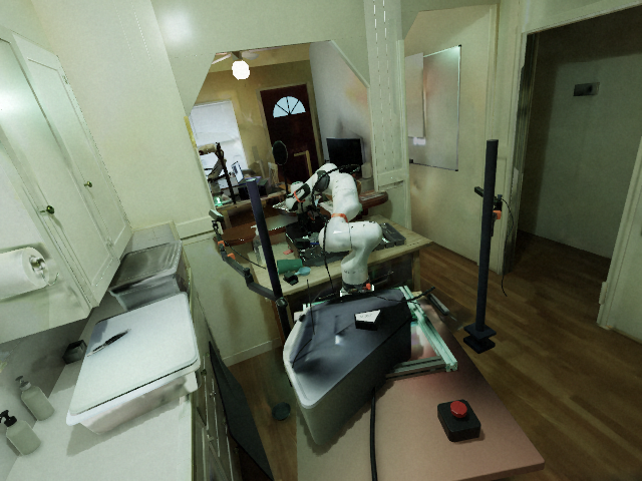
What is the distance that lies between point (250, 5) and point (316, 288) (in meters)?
1.645

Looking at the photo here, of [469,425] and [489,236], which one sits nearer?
[469,425]

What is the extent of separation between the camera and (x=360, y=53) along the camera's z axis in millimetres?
2088

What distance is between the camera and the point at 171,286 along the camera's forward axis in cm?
153.7

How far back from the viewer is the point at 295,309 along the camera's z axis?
1762 millimetres

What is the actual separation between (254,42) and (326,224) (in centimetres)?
132.3

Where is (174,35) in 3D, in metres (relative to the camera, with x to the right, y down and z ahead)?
(-0.795, -1.110, 1.699)

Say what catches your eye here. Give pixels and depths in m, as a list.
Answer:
- clear plastic box (168, 285): 1.530 m
- flat box (121, 413): 1.031 m
- soap dispenser (31, 398): 1.092 m

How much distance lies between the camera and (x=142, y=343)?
4.001ft

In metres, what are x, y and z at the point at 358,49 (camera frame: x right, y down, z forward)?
(0.249, -1.263, 2.075)

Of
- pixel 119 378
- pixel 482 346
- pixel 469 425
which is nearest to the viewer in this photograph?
pixel 469 425

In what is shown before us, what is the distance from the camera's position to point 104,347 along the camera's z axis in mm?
1222

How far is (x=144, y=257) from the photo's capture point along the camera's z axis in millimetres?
1716

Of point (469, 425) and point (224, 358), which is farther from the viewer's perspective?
point (224, 358)

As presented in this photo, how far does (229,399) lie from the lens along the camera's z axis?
1.728 meters

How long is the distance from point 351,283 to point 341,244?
184 millimetres

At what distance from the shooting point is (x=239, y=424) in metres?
1.644

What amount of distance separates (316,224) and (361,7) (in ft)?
4.636
